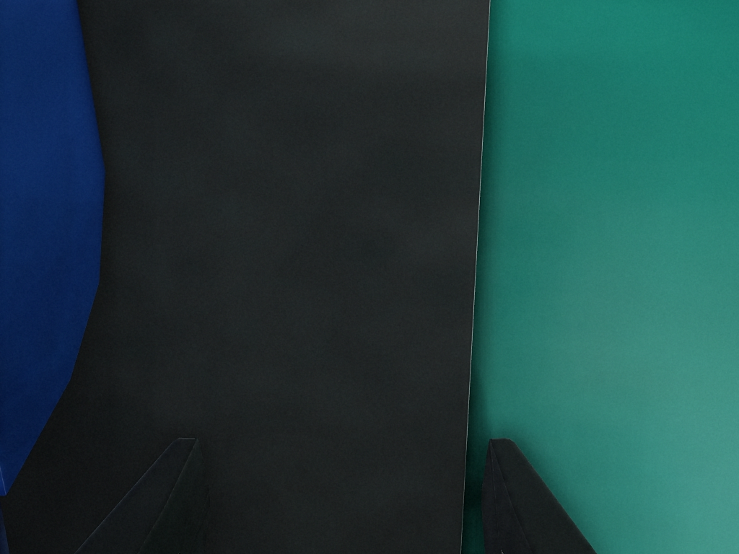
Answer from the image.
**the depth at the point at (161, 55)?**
11.1 cm.

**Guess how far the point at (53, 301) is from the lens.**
9.6 cm.

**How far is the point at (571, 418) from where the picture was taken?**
10.6 cm.

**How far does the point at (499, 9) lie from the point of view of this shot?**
10.4 cm.

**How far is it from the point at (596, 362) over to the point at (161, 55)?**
8.0 cm.

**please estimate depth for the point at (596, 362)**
10.5 cm.

